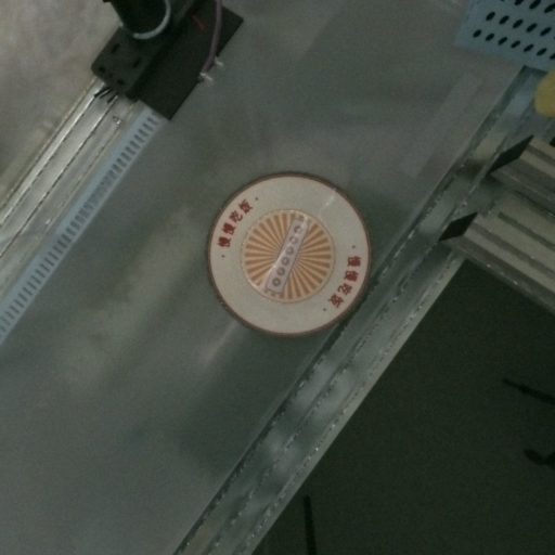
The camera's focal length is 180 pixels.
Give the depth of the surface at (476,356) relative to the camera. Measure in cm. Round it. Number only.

94

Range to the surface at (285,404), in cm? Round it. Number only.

23

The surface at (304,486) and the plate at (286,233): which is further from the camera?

surface at (304,486)

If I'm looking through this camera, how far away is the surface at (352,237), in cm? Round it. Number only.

21

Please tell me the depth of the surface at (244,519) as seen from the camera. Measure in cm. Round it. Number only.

22

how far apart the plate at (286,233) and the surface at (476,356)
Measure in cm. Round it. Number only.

136

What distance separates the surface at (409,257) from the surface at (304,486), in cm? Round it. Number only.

136

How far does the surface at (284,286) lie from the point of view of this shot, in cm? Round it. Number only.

22

